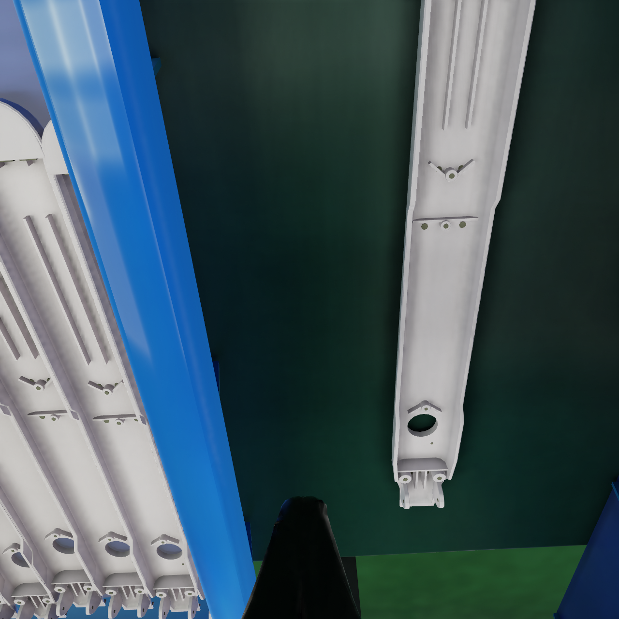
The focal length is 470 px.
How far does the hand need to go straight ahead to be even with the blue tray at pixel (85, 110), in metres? About 0.016 m
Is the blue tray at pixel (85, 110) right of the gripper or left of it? Left
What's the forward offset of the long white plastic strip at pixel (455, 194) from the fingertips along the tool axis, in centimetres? About 9.2 cm
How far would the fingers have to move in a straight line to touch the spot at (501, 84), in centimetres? About 12.8 cm
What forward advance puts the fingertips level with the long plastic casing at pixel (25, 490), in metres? About 0.087 m
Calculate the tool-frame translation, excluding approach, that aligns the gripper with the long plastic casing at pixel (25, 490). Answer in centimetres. 13.2 cm left and 10.0 cm down
